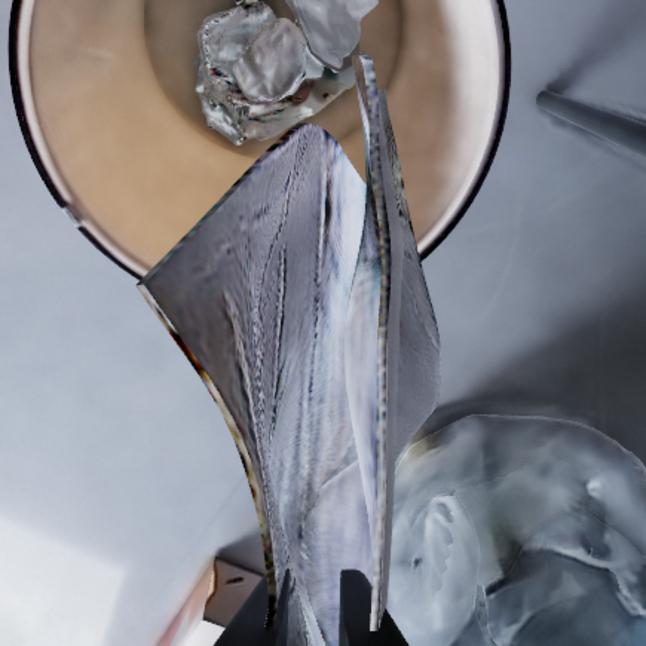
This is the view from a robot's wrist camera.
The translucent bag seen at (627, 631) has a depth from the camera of 78.4cm.
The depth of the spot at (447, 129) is 46.4cm.
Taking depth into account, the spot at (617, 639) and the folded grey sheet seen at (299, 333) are 79.6cm apart.
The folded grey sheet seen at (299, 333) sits 13.5cm from the camera.
